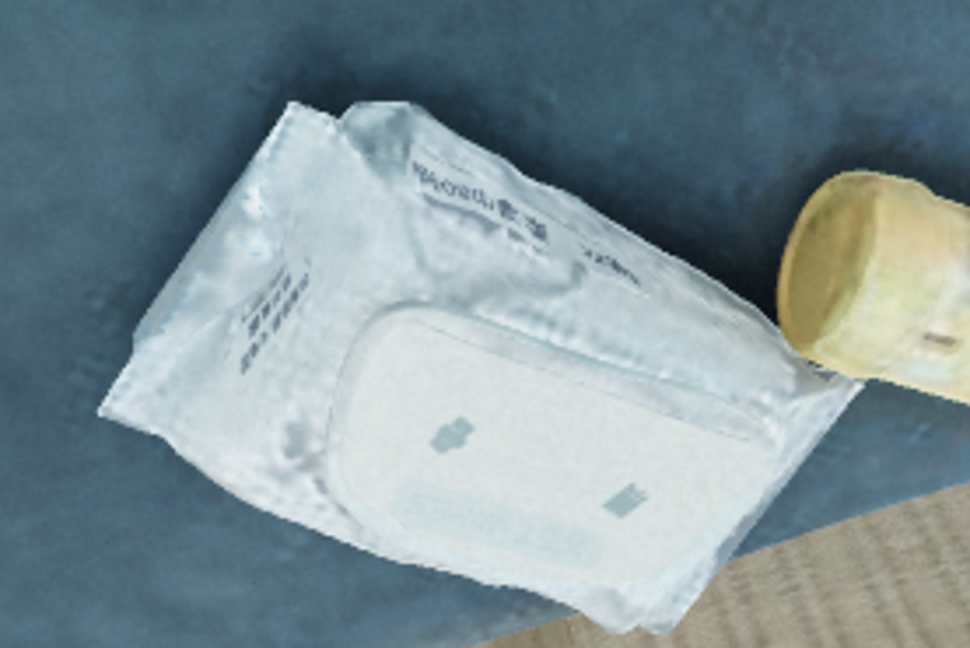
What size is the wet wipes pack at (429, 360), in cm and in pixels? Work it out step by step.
Real span ≈ 17.1 cm
Opposite edges: (204, 227), (738, 542)
Span in the image = √((738 − 204)² + (542 − 227)²) = 620 px
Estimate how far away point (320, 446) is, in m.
0.401
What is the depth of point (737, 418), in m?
0.424
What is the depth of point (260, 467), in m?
0.406
